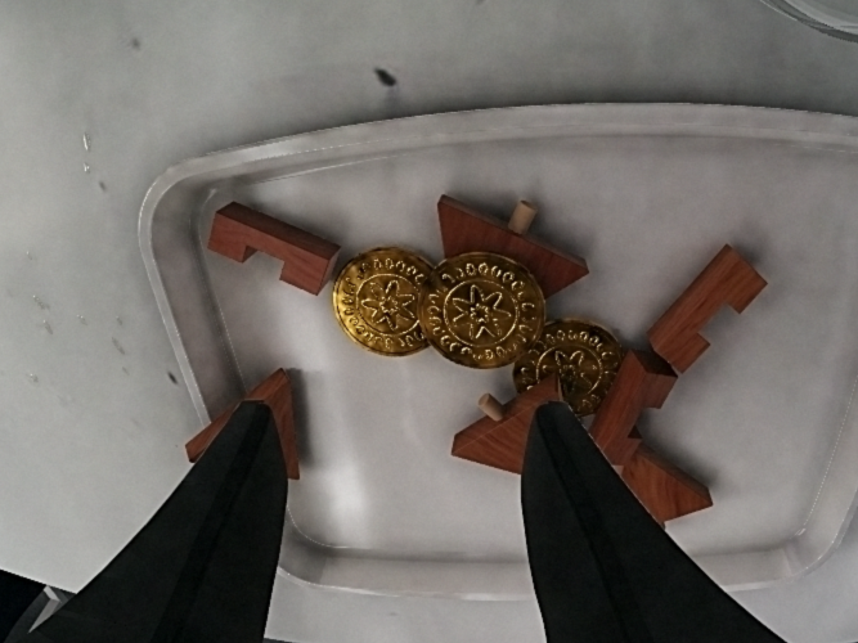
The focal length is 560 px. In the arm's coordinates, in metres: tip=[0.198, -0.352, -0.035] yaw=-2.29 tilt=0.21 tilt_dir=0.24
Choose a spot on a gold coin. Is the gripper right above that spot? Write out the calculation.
Gold coin: at (486, 331)
Going straight down, the gripper lands at: (443, 305)
Offset right in the image: about 0.012 m
Offset up in the image: about -0.007 m
Image right, in the arm's axes = (cos(yaw), sin(yaw)) = (cos(-2.29), sin(-2.29)) = (-0.659, -0.752)
Image up, in the arm's axes = (-sin(yaw), cos(yaw)) = (0.752, -0.659)
Move = offset right * image right + offset up * image up = 0.012 * (-0.659, -0.752) + (-0.007) * (0.752, -0.659) = (-0.013, -0.004) m
Goal = tip + move = (0.198, -0.352) + (-0.013, -0.004) = (0.185, -0.356) m
Length of the move = sqrt((-0.013)^2 + (-0.004)^2) = 0.014 m
Lined up (within 0.02 m)? 0.014 < 0.02, so yes
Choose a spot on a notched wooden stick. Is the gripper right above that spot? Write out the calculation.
Notched wooden stick: at (675, 332)
Going straight down, the gripper lands at: (443, 305)
Offset right in the image: about 0.064 m
Offset up in the image: about -0.001 m
Image right, in the arm's axes = (cos(yaw), sin(yaw)) = (cos(-2.29), sin(-2.29)) = (-0.659, -0.752)
Image up, in the arm's axes = (-sin(yaw), cos(yaw)) = (0.752, -0.659)
Move = offset right * image right + offset up * image up = 0.064 * (-0.659, -0.752) + (-0.001) * (0.752, -0.659) = (-0.043, -0.047) m
Goal = tip + move = (0.198, -0.352) + (-0.043, -0.047) = (0.155, -0.399) m
Length of the move = sqrt((-0.043)^2 + (-0.047)^2) = 0.064 m
Lined up (within 0.02 m)? 0.064 >= 0.02, so no
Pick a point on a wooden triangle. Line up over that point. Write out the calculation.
Wooden triangle: at (534, 253)
Going straight down, the gripper lands at: (443, 305)
Offset right in the image: about 0.022 m
Offset up in the image: about 0.016 m
Image right, in the arm's axes = (cos(yaw), sin(yaw)) = (cos(-2.29), sin(-2.29)) = (-0.659, -0.752)
Image up, in the arm's axes = (-sin(yaw), cos(yaw)) = (0.752, -0.659)
Move = offset right * image right + offset up * image up = 0.022 * (-0.659, -0.752) + 0.016 * (0.752, -0.659) = (-0.002, -0.027) m
Goal = tip + move = (0.198, -0.352) + (-0.002, -0.027) = (0.196, -0.379) m
Length of the move = sqrt((-0.002)^2 + (-0.027)^2) = 0.027 m
Lined up before the move (within 0.02 m)? 0.027 >= 0.02, so no
